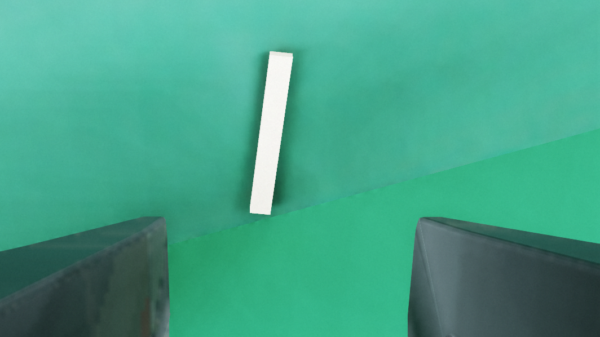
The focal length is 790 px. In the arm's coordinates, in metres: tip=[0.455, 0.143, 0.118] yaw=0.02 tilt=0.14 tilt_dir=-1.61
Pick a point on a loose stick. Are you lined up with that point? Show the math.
Loose stick: at (259, 194)
Where the gripper would land: (281, 164)
Offset right in the image ≈ -0.003 m
Offset up in the image ≈ -0.003 m
Image right, in the arm's axes = (cos(yaw), sin(yaw)) = (cos(0.02), sin(0.02)) = (1.000, 0.020)
Image up, in the arm's axes = (-sin(yaw), cos(yaw)) = (-0.020, 1.000)
Move = offset right × image right + offset up × image up = -0.003 × (1.000, 0.020) + (-0.003) × (-0.020, 1.000) = (-0.003, -0.003) m
Goal = tip + move = (0.455, 0.143) + (-0.003, -0.003) = (0.452, 0.140) m
Distance to move = √((-0.003)² + (-0.003)²) = 0.004 m
Lined up (within 0.02 m)? 0.004 < 0.02, so yes
